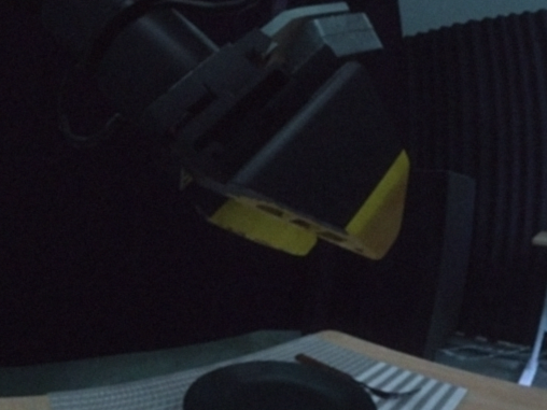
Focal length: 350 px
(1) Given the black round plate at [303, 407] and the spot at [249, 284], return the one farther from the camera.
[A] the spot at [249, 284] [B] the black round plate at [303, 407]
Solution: [A]
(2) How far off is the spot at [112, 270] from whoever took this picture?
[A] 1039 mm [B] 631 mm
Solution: [A]
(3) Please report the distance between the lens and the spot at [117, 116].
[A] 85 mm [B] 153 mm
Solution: [B]
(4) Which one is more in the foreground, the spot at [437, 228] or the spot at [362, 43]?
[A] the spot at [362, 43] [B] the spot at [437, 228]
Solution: [A]
